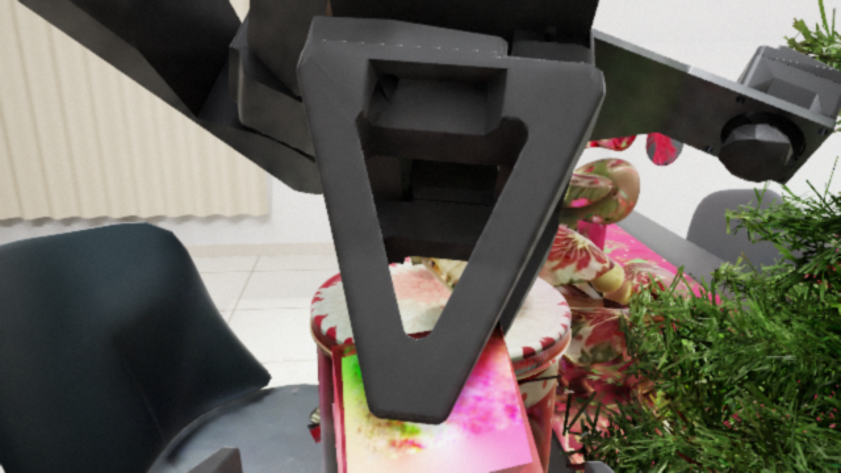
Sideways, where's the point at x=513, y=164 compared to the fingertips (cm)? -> right: 2.1
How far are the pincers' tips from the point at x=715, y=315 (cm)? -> 23.3
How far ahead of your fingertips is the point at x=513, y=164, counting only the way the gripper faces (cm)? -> 5.0
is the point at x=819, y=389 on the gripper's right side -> Yes
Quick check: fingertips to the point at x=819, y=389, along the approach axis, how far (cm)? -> 14.3
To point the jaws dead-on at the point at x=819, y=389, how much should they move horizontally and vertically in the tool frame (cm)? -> right: 17.7, down: 8.4
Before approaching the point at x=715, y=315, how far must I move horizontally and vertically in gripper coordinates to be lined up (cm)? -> right: 14.0, down: 6.5
